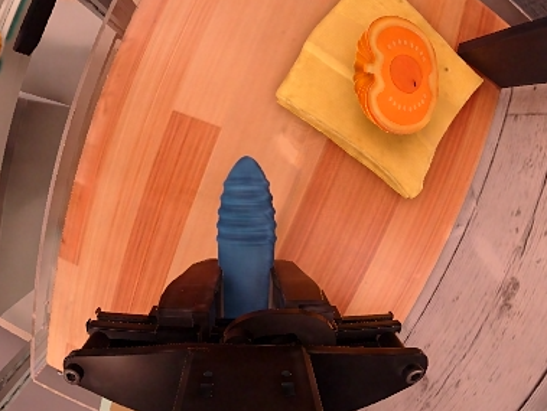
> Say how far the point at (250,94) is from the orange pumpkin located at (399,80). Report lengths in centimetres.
8.2
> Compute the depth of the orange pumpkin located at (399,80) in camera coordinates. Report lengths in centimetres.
15.2
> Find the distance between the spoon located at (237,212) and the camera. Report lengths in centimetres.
11.9
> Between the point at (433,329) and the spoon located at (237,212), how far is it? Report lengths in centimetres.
15.4
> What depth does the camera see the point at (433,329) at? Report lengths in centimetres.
18.4
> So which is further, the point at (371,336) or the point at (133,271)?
point at (133,271)
